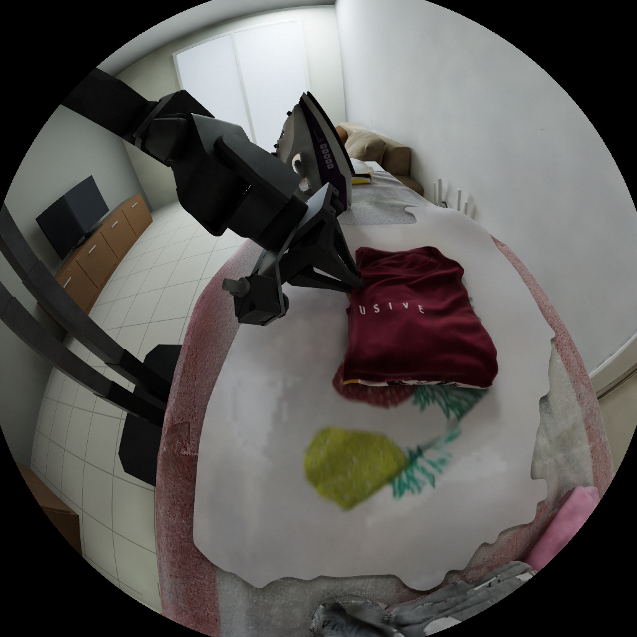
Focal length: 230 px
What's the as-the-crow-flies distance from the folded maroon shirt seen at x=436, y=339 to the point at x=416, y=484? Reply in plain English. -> roughly 0.128 m
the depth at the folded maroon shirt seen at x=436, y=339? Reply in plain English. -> It's 0.183 m away.
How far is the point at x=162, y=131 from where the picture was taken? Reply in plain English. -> Roughly 0.142 m.
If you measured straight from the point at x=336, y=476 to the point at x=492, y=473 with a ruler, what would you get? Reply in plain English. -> I get 0.148 m.
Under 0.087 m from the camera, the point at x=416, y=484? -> no
